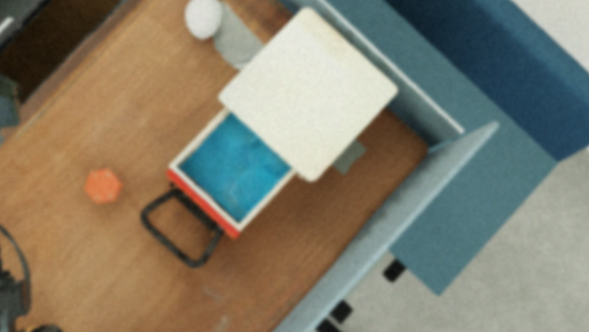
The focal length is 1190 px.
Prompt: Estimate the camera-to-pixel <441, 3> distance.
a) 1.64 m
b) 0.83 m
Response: a) 1.64 m

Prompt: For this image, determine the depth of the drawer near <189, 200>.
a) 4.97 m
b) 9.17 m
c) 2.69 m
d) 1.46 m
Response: d) 1.46 m

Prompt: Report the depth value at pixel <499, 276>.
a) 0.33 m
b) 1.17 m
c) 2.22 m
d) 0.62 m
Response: c) 2.22 m

